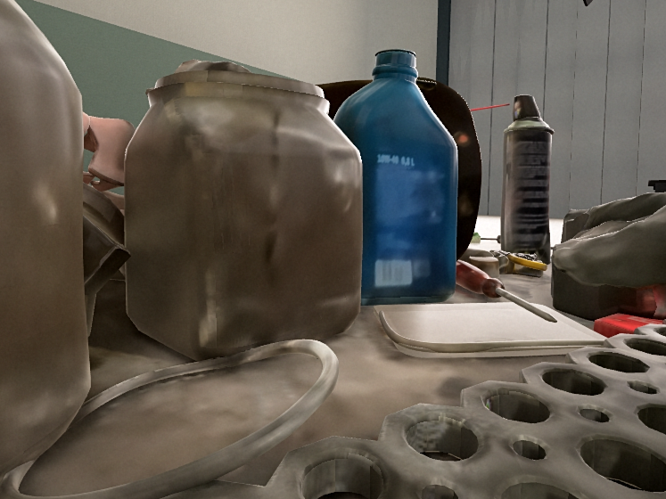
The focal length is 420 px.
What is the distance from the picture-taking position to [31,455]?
147mm

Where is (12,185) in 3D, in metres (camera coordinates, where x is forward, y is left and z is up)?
(0.129, 0.095, 0.020)

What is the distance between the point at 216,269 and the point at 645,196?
0.400 meters

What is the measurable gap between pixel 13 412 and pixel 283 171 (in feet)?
0.493

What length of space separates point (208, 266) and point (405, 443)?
13.1 centimetres

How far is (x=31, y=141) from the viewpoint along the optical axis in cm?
13.5

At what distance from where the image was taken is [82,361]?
0.171m

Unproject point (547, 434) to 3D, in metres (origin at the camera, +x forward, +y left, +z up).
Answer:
(0.140, -0.071, -0.061)

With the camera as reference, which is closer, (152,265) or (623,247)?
(152,265)

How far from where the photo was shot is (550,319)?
29.6 cm

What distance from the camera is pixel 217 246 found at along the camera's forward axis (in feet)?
0.715

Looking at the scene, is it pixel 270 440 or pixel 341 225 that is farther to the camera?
pixel 341 225

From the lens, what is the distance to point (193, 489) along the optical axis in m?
0.121

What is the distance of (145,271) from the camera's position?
0.263 meters

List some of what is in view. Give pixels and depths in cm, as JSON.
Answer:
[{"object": "red handled screwdriver", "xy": [492, 290], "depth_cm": 37.6}, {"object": "black spray can", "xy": [523, 236], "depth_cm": 58.9}, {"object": "flat off-white lid", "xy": [501, 339], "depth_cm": 26.0}]

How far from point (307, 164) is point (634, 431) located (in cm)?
19.2

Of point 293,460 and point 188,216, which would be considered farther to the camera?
point 188,216

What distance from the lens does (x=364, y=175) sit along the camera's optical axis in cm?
34.3
